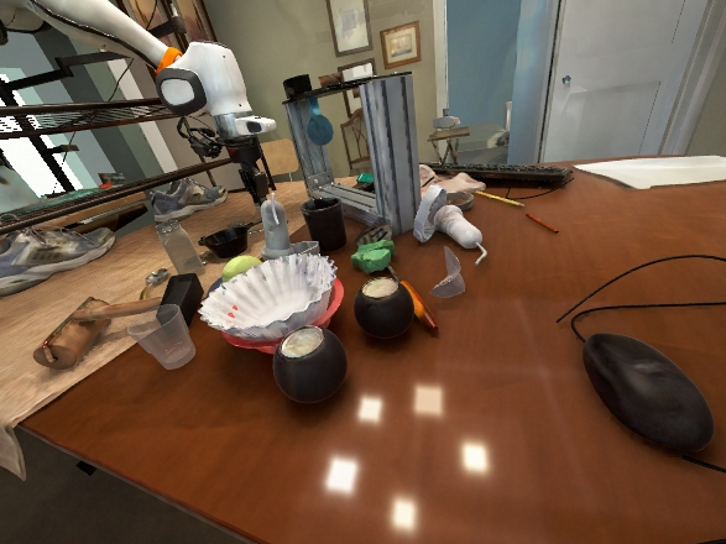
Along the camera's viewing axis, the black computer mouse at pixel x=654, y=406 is 18.9 cm out.
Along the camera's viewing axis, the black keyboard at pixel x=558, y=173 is 64.2 cm out.
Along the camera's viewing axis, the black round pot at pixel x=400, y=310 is 30.4 cm out.
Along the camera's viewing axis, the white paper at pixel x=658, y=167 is 64.5 cm out.
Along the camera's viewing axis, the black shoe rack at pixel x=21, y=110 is 52.7 cm out.
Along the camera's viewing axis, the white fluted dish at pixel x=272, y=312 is 38.3 cm out.
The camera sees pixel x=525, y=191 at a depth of 66.8 cm.
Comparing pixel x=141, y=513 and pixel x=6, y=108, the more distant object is pixel x=141, y=513.
